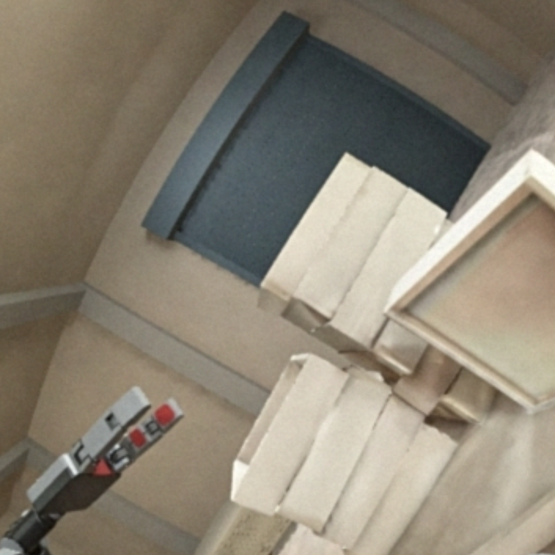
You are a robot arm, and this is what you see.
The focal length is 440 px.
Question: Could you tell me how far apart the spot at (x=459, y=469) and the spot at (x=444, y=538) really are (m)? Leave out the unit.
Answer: 0.092

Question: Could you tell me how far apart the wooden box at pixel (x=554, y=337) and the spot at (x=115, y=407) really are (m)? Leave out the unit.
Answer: 0.549

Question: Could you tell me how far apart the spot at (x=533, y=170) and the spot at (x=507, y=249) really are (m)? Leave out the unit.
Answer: 0.073

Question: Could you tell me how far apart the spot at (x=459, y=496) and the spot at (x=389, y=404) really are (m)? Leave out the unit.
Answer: 0.143

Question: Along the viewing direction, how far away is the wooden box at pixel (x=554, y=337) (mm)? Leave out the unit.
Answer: 328

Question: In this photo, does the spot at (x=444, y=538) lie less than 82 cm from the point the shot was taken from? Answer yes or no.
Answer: Yes.

